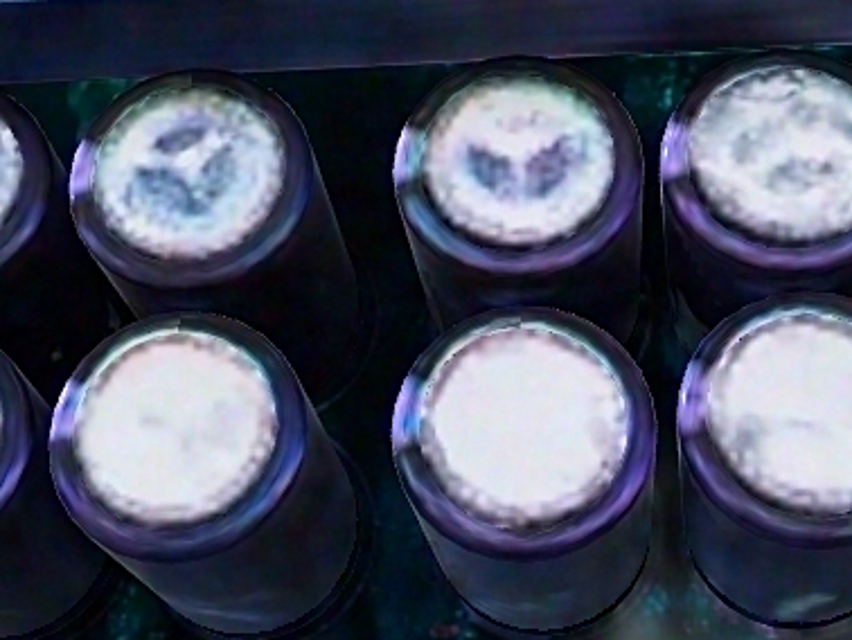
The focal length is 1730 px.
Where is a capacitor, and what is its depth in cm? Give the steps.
Pixel: (242, 458)
Edges: (124, 565), (301, 387)
Apparent span = √((301 − 124)² + (565 − 387)²) = 251 px
True span ≈ 3.3 cm
Distance from the camera = focal length × true span ÷ apparent span = 1730 × 3.3 ÷ 251 = 22.7 cm
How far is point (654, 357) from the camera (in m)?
0.30
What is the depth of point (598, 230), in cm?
23.7
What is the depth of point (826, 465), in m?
0.22
